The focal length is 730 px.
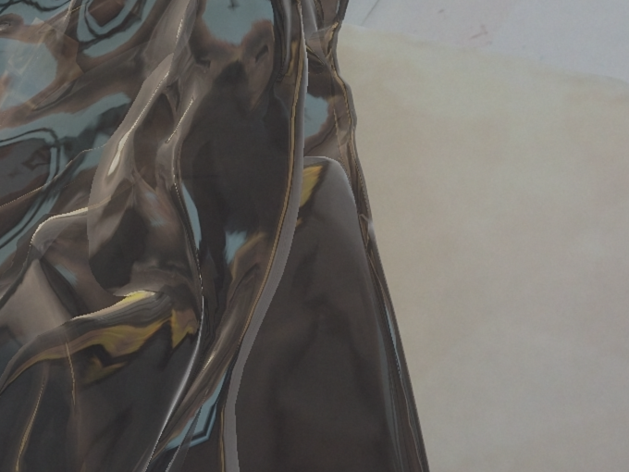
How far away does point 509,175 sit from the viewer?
0.149 m

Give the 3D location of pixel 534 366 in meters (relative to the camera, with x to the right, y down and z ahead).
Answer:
(0.037, 0.022, 0.127)

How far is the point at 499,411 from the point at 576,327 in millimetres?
19

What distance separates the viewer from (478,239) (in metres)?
0.144

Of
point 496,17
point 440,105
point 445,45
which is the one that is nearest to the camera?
point 440,105

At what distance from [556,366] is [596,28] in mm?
610

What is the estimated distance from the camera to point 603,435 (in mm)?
117

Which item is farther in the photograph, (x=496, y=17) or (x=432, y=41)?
(x=496, y=17)

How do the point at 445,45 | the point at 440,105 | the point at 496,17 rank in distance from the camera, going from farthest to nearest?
1. the point at 496,17
2. the point at 445,45
3. the point at 440,105

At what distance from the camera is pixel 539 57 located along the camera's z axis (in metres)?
0.684

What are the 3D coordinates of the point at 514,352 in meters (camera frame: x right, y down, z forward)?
(0.034, 0.020, 0.129)

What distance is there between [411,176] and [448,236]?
20 mm

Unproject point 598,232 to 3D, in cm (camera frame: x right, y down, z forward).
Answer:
(5.0, -0.1, 13.2)

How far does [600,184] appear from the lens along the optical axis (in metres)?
0.138

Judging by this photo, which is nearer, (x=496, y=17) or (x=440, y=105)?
(x=440, y=105)

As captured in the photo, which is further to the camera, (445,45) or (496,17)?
(496,17)

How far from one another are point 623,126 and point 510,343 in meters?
0.049

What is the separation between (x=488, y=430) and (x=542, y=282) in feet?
0.091

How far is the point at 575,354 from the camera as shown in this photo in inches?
4.88

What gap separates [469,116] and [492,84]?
0.011 m

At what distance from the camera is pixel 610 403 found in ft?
0.387

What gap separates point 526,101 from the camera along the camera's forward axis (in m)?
0.160

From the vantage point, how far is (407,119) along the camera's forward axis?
6.81 inches
